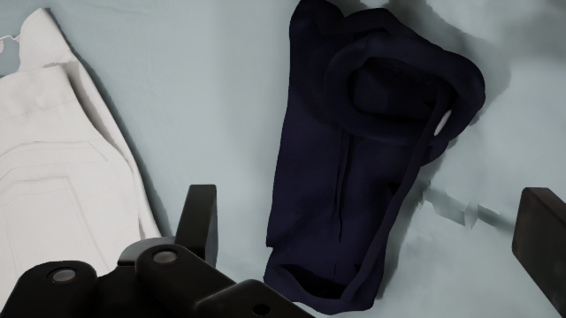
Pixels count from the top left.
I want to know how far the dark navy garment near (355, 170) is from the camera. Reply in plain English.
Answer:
The depth is 0.359 metres.
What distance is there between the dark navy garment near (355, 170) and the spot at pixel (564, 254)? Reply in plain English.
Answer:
~0.226 metres
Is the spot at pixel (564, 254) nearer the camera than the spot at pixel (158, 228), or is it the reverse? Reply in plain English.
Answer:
The spot at pixel (564, 254) is in front.
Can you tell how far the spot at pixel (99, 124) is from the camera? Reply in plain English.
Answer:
Depth: 0.485 metres.
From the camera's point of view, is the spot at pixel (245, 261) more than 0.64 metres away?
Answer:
nope
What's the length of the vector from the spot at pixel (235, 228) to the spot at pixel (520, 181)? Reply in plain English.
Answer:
About 0.218 metres.
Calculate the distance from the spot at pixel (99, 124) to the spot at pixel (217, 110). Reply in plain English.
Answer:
Around 0.120 metres, point to point.
